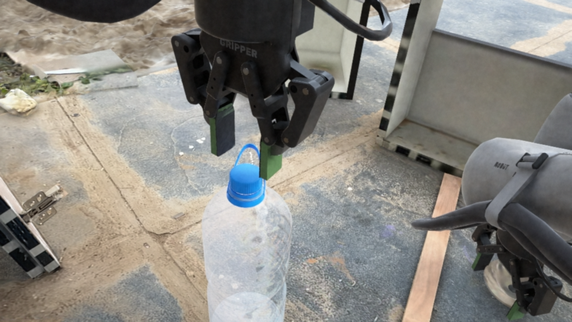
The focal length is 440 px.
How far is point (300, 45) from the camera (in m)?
1.38
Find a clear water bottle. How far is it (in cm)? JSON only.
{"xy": [241, 222], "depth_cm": 40.0}
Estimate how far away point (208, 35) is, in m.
0.33
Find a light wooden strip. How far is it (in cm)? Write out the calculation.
Pixel: (416, 303)
Opposite edges: (415, 273), (438, 279)
Size in pixels = √((438 − 415)² + (279 − 273)²) = 24 px
Real size ≈ 3.9 cm
Distance = focal length × real size ÷ size in pixels = 440 × 3.9 ÷ 24 = 71.5 cm
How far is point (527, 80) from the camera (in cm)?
90.4
